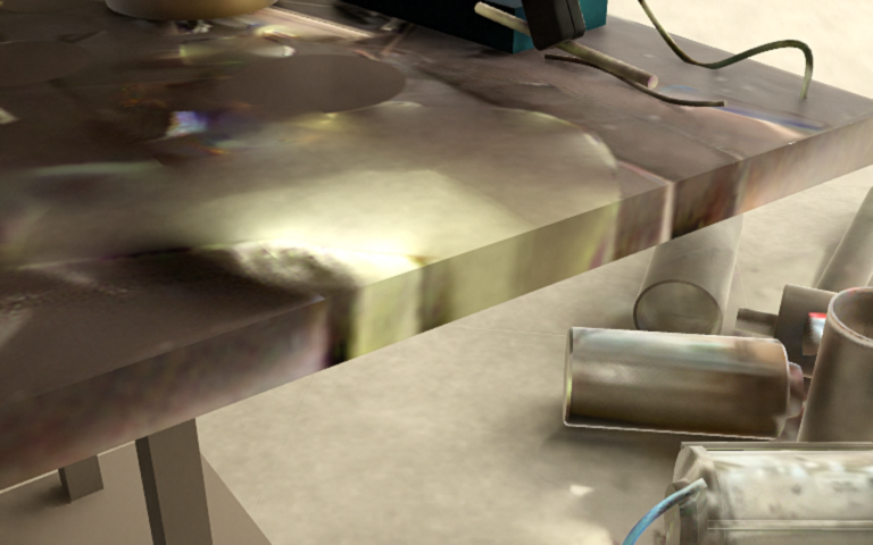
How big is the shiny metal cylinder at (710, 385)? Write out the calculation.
Real span ≈ 30.7 cm
Opposite edges: (563, 376), (803, 391)
Span in pixels = √((803 - 563)² + (391 - 376)²) = 240 px
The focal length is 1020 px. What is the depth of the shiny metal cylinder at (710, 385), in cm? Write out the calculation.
Distance = focal length × real span / span in pixels = 1020 × 30.7 / 240 = 130.5 cm
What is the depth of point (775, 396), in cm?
126.8
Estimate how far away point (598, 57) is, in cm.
41.3
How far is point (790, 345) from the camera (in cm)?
140.6
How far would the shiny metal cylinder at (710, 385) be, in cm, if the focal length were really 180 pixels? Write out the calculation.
Distance = focal length × real span / span in pixels = 180 × 30.7 / 240 = 23.0 cm
